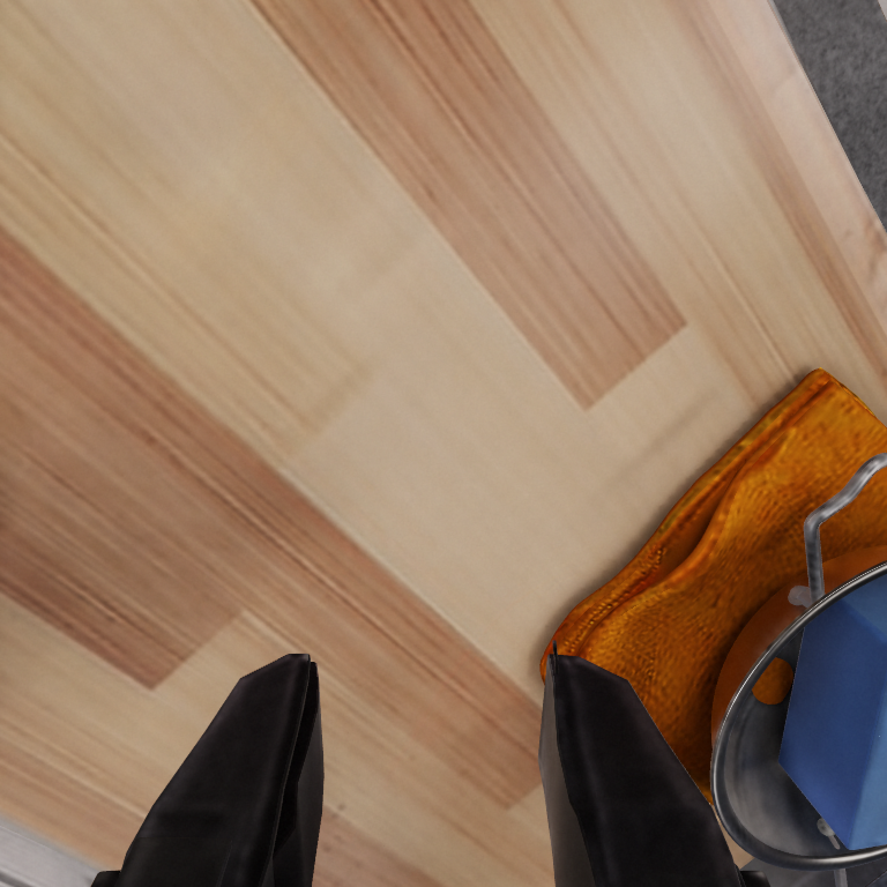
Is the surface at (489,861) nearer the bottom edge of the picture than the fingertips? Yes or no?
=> Yes.
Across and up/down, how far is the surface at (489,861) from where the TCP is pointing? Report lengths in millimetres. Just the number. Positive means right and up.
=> (15, -119)
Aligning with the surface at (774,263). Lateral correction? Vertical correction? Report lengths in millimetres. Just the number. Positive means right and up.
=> (76, 55)
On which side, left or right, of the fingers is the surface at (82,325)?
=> left
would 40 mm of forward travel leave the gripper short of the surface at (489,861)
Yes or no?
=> Yes.
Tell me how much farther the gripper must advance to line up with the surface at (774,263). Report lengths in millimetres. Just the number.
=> 81
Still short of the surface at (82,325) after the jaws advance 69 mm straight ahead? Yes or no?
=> No.
